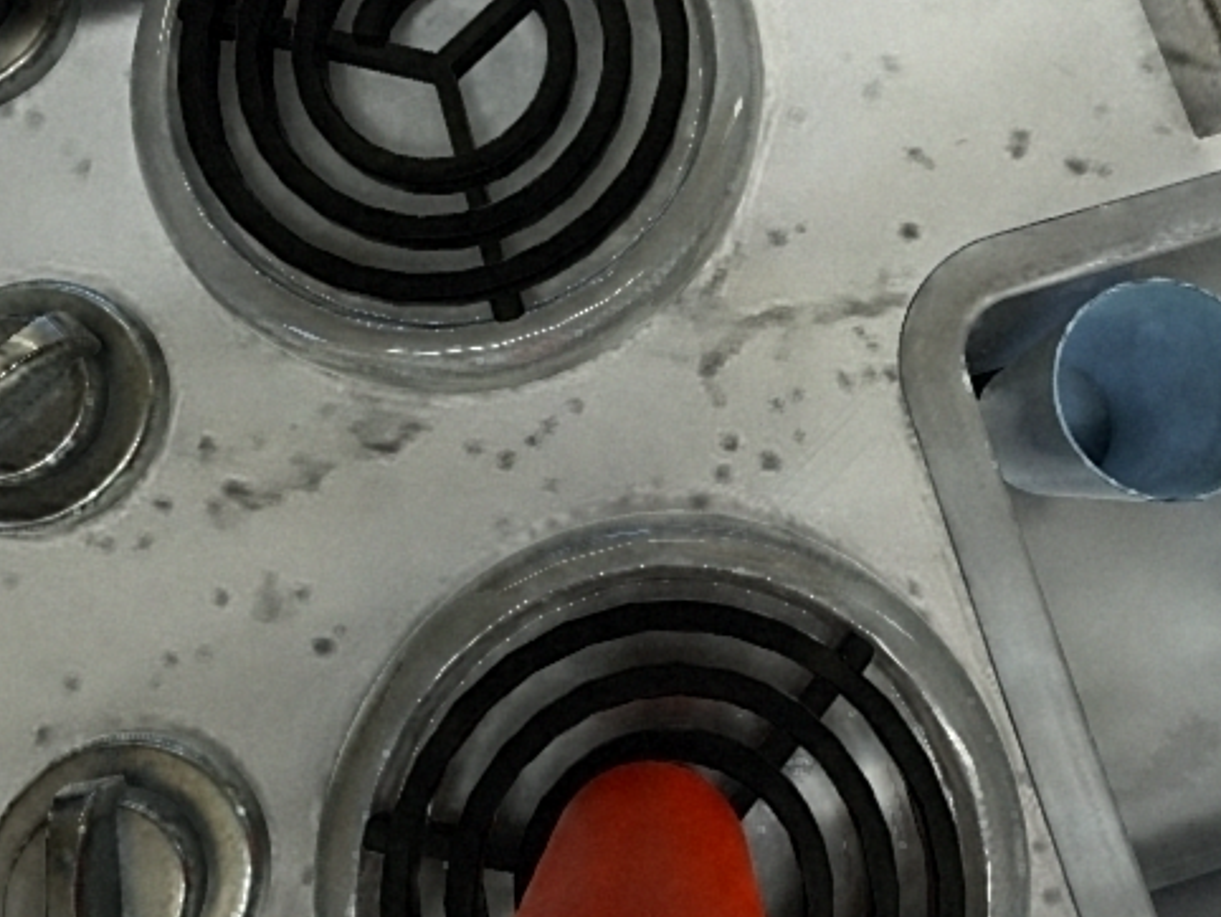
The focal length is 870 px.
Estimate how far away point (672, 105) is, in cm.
17.4
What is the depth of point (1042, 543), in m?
0.244
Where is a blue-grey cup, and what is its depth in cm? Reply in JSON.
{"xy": [1169, 419], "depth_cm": 22.1}
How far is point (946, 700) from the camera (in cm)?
16.3
